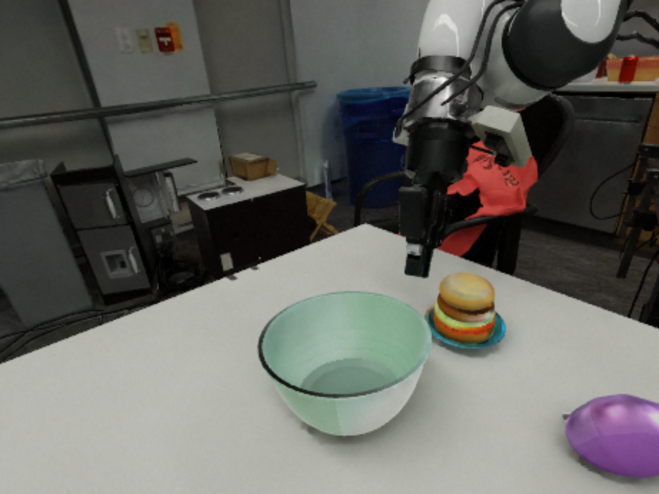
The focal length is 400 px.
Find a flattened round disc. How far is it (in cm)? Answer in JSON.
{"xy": [448, 321], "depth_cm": 46.5}
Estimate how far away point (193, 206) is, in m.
2.167
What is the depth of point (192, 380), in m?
0.452
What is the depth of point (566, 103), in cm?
111.6
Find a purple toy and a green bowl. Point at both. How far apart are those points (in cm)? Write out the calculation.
Purple toy: pixel (616, 424), depth: about 30.2 cm
Green bowl: pixel (325, 371), depth: about 44.7 cm
Difference across the image: about 22.7 cm
Depth difference = 44.7 - 30.2 = 14.5 cm
Straight-line distance = sqrt(difference across the image^2 + depth difference^2) = sqrt(22.7^2 + 14.5^2) = 26.9 cm
